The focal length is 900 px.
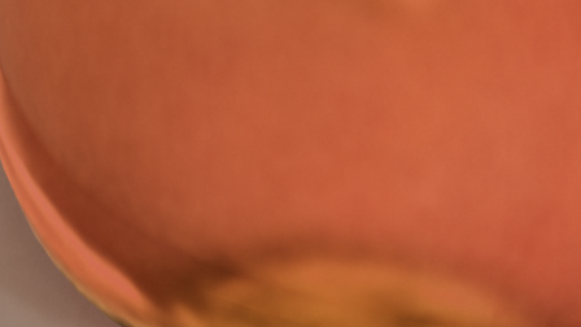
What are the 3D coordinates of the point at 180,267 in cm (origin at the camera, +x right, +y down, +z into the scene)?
(-0.9, 0.9, 7.4)

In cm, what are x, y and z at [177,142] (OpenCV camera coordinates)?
(-0.9, -0.2, 6.8)

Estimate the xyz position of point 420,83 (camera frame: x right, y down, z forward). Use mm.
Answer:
(9, -6, 66)

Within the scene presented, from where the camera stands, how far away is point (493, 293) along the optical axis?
0.067m

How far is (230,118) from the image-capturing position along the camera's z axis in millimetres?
67

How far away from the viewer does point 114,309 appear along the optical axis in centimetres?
9.0

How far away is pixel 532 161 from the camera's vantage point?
66 mm

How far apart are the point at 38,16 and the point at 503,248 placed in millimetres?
45

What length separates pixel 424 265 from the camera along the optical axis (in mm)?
66

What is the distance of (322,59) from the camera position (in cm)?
6.6

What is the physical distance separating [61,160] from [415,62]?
35 millimetres

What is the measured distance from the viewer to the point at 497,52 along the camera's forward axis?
67mm

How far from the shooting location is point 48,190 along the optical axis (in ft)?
0.274

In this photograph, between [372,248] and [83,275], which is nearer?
[372,248]

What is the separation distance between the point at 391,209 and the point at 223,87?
0.050ft

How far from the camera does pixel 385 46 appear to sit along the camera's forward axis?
0.067 m

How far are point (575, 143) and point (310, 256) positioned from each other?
2.1 cm

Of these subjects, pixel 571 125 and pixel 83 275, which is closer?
pixel 571 125

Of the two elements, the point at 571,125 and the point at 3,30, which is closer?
the point at 571,125

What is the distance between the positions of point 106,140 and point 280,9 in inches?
0.71
